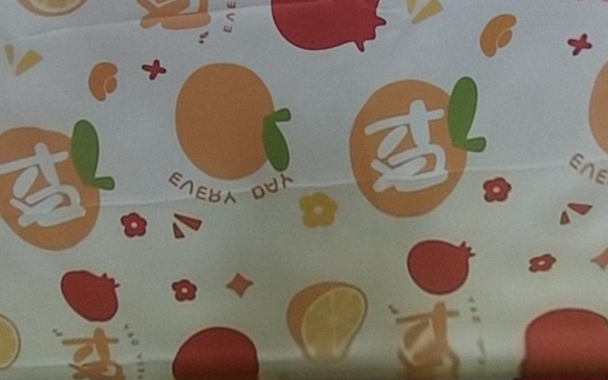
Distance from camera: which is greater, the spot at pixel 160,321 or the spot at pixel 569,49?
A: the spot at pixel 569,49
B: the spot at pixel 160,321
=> B
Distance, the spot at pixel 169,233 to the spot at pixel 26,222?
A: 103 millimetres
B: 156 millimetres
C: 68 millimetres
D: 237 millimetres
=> B
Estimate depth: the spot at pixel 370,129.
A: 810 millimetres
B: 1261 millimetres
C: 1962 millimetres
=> A
